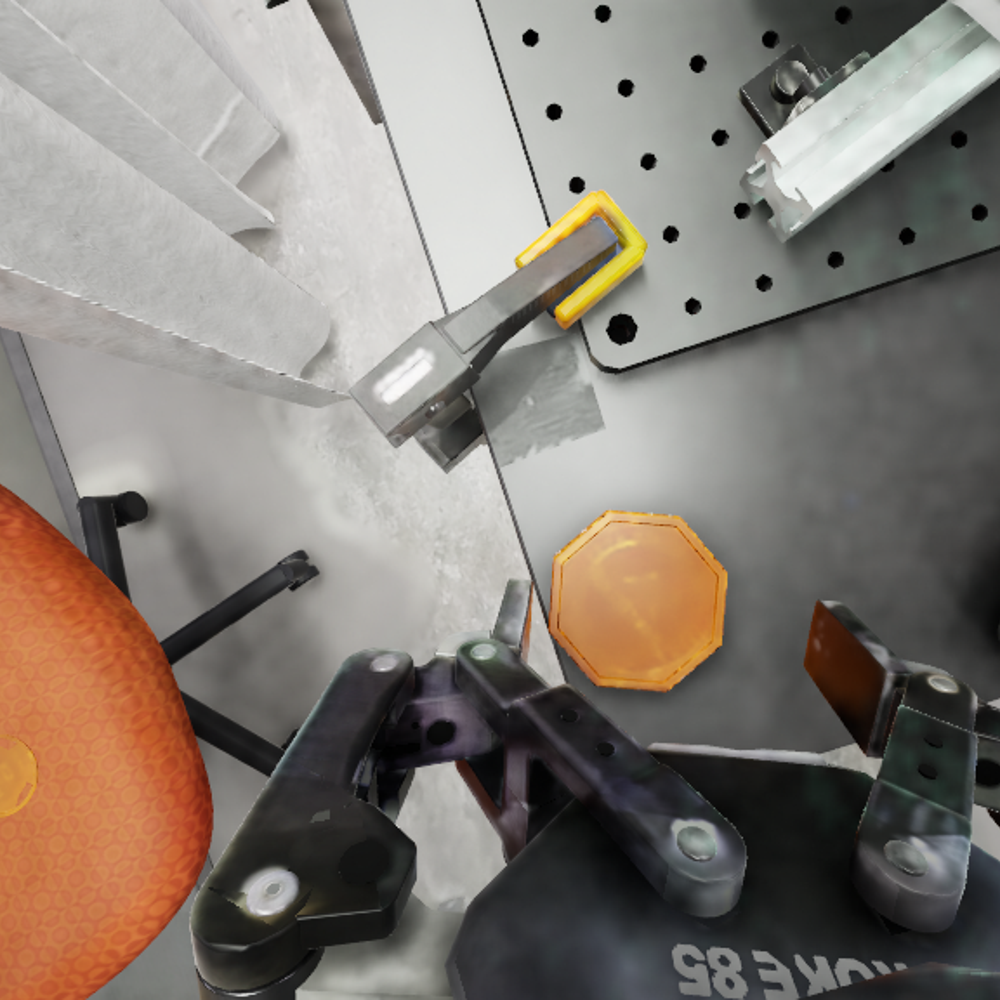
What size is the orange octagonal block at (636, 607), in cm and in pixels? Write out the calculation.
Physical size: about 6.4 cm
Edge pixels: (630, 689), (644, 512)
Apparent size = sqrt((644 - 630)^2 + (689 - 512)^2) = 178 px
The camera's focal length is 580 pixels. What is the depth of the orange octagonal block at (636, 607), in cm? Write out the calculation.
Depth = focal length * physical size / apparent size = 580 * 6.4 / 178 = 20.9 cm
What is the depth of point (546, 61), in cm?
19.5
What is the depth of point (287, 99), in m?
0.992
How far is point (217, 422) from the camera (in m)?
1.019
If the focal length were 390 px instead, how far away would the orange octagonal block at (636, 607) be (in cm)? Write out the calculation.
Depth = focal length * physical size / apparent size = 390 * 6.4 / 178 = 14.0 cm
